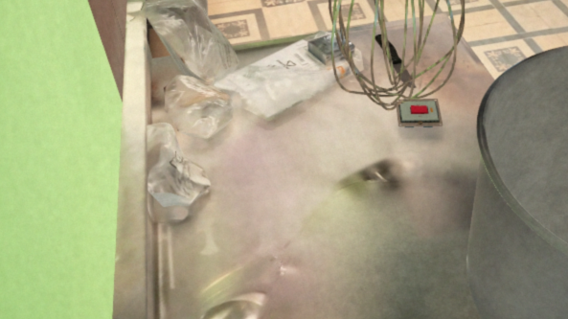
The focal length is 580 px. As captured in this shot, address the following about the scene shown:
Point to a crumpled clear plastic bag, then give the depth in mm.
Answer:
(193, 56), 1240 mm

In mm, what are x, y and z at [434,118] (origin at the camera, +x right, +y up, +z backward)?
(288, 79, -1116)

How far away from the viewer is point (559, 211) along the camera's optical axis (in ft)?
2.819

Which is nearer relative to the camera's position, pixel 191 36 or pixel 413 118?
pixel 413 118

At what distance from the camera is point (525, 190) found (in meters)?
0.837

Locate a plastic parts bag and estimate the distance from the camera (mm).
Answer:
[259,80], 1241 mm

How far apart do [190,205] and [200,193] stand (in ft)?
0.095

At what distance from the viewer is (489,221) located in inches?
24.22

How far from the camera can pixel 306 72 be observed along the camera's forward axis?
1278mm

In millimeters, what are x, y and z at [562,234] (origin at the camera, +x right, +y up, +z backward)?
(414, -111, -865)

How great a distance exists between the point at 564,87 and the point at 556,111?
0.036 metres

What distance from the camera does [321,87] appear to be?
1.234 metres

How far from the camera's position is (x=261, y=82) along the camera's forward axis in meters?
1.236

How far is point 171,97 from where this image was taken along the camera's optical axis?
1.198m

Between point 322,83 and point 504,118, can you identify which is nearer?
point 504,118

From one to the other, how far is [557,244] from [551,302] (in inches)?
3.65

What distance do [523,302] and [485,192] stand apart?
0.395ft

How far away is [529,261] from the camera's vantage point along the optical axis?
564mm

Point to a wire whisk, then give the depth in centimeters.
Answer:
(415, 57), 75.3 centimeters

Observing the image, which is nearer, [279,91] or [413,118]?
[413,118]
